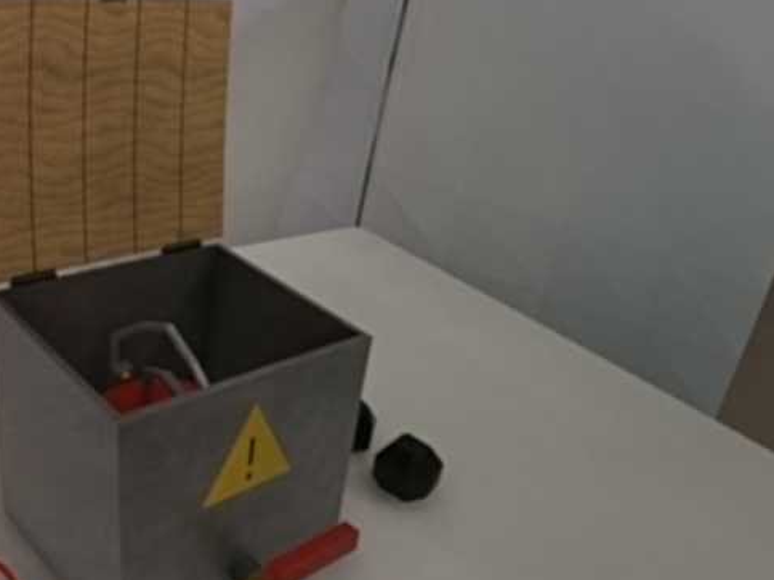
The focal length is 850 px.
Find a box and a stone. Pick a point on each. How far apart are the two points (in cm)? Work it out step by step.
Box: at (114, 170), depth ≈ 34.9 cm
Stone: at (411, 457), depth ≈ 45.4 cm
Gap across the image ≈ 18.7 cm
Depth gap = 45.4 − 34.9 = 10.5 cm
Distance = √(gap across the image² + depth gap²) = √(18.7² + 10.5²) = 21.4 cm
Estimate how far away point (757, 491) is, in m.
0.56
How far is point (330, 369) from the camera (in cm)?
34.9
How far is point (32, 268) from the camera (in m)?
0.33
